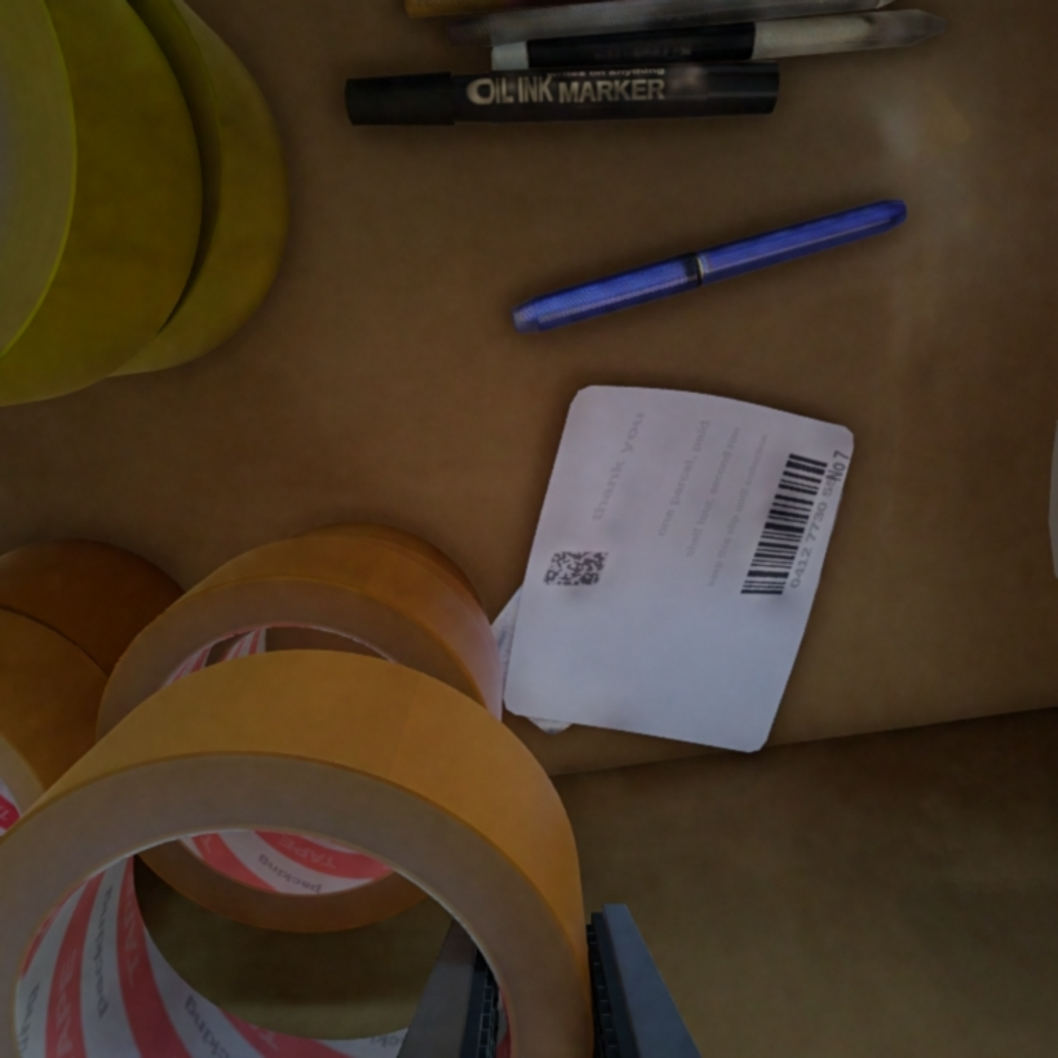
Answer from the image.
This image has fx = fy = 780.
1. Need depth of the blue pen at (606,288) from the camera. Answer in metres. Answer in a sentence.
Judging by eye, the blue pen at (606,288) is 0.257 m from the camera.
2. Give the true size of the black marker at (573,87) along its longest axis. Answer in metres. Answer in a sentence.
Judging from the image, the black marker at (573,87) is about 0.108 m long.
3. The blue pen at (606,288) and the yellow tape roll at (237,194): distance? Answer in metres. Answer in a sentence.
The yellow tape roll at (237,194) lies at a distance from the blue pen at (606,288) of about 0.115 m.
